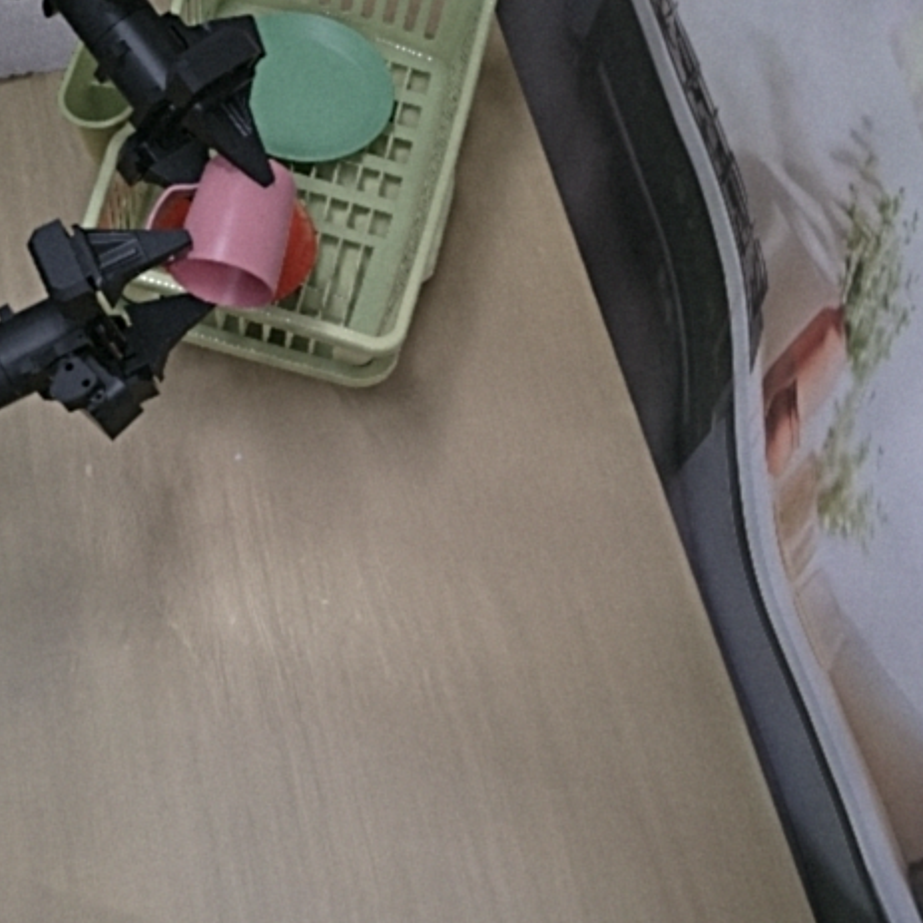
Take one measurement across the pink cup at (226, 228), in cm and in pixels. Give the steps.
Physical span: about 10.2 cm
Opposite edges: (151, 213), (286, 240)
Apparent span = sqrt((286 - 151)^2 + (240 - 213)^2) = 138 px
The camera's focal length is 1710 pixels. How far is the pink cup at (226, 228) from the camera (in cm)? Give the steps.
Distance = focal length * physical span / apparent span = 1710 * 10.2 / 138 = 126.4 cm
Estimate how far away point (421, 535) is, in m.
1.50
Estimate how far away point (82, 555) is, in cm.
144.3
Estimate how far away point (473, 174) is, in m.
1.70
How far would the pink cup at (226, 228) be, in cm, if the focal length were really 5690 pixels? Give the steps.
Distance = focal length * physical span / apparent span = 5690 * 10.2 / 138 = 420.6 cm
